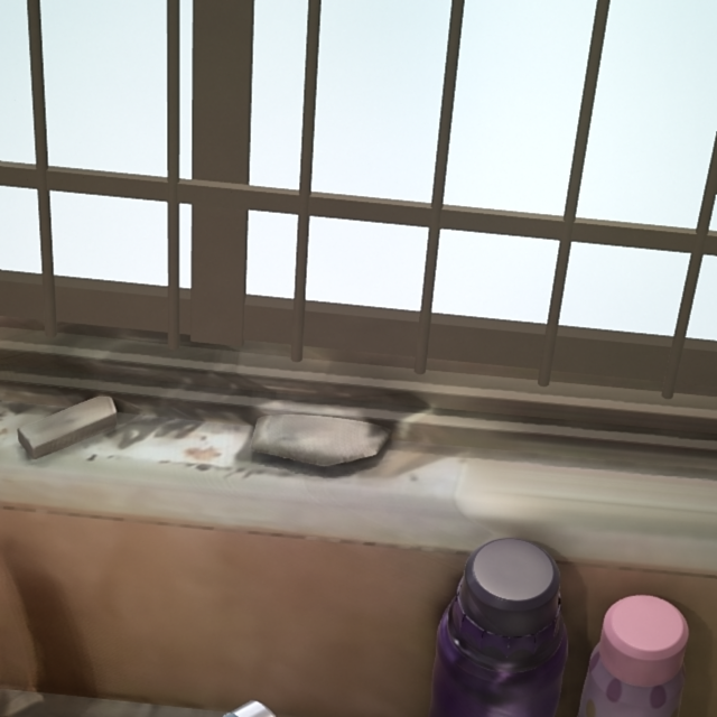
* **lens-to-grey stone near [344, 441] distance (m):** 1.7
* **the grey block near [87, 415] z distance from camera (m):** 1.7
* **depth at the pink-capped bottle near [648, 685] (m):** 1.6
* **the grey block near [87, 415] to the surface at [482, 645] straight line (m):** 0.3
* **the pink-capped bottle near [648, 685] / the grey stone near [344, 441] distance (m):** 0.3
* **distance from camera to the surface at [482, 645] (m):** 1.6
